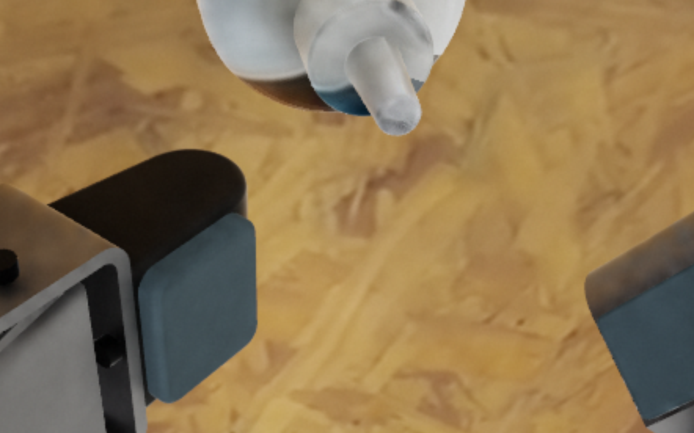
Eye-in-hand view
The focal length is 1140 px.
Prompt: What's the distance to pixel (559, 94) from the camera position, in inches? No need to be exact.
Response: Maybe 13 in.

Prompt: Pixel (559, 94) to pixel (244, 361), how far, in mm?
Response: ~127 mm

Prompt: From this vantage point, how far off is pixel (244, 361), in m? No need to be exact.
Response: Close to 0.36 m.

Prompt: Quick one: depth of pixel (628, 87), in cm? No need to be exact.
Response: The camera is 34 cm from pixel (628, 87).

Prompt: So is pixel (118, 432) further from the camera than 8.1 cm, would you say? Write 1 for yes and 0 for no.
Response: 1

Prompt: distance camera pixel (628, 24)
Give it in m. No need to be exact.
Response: 0.32 m.

